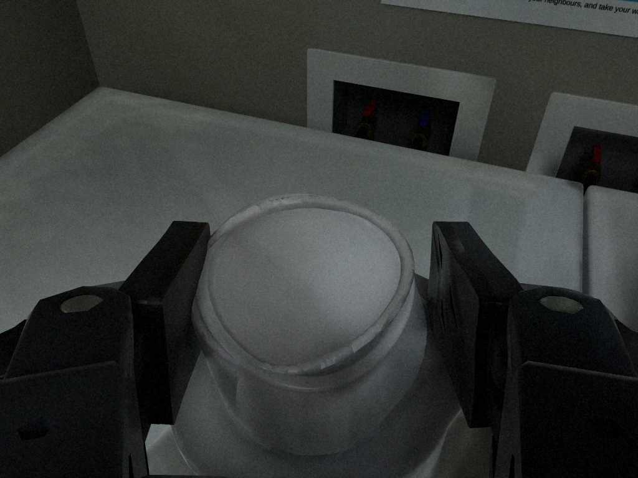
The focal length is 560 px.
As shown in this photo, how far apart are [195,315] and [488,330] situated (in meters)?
0.047

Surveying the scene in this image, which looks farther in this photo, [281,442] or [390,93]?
[390,93]

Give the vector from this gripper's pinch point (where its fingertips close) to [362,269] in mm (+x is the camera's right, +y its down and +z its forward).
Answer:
(8, 1, -10)

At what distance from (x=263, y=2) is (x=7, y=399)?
0.839m

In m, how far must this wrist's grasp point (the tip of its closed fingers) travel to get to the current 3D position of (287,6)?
0.757

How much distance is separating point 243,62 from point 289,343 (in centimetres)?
84.4

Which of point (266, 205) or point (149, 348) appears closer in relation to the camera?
point (149, 348)

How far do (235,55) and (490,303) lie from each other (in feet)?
2.839

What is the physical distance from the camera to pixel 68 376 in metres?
0.046

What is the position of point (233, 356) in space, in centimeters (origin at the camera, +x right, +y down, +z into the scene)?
(-1.4, 1.9, 8.8)

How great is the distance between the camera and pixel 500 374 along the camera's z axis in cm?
7.1

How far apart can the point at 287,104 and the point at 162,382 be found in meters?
0.854

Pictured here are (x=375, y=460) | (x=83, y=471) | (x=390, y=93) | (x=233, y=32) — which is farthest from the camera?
(x=390, y=93)

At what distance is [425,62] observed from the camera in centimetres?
77.8

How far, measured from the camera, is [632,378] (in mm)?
46

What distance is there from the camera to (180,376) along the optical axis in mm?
88

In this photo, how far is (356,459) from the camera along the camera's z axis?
0.102 m

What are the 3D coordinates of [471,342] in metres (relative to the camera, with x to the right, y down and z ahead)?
(0.022, 0.015, 0.082)

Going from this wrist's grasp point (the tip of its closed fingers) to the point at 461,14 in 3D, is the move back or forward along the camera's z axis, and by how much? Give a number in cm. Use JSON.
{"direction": "forward", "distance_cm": 60.5}

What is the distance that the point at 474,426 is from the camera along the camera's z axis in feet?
0.270

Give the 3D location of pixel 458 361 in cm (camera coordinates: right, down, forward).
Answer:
(2.2, 2.0, 8.9)

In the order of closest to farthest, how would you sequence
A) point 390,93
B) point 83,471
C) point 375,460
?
point 83,471 < point 375,460 < point 390,93

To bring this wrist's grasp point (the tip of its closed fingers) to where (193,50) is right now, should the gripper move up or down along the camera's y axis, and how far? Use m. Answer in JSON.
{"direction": "up", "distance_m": 0.308}

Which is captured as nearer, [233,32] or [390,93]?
[233,32]

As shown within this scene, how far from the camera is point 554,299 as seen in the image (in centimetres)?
6.9

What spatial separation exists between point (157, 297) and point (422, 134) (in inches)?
32.61

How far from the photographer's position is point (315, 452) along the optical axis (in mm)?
98
